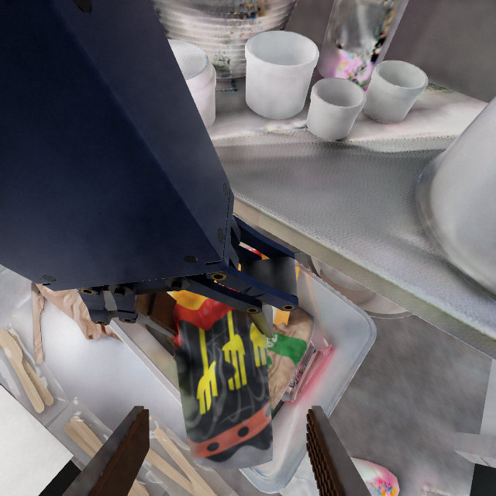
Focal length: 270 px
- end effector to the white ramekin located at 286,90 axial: 0.126 m.
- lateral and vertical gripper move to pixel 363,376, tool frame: Right: 0.205 m and down: 0.140 m.
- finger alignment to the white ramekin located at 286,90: Right: 0.047 m and up: 0.235 m.
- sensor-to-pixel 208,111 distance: 0.260 m.
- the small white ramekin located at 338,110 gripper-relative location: Right: 0.091 m, up: 0.208 m and forward: 0.108 m.
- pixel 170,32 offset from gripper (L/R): Left: 0.069 m.
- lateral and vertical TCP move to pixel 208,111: Left: 0.028 m and up: 0.213 m.
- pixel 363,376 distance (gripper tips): 0.398 m.
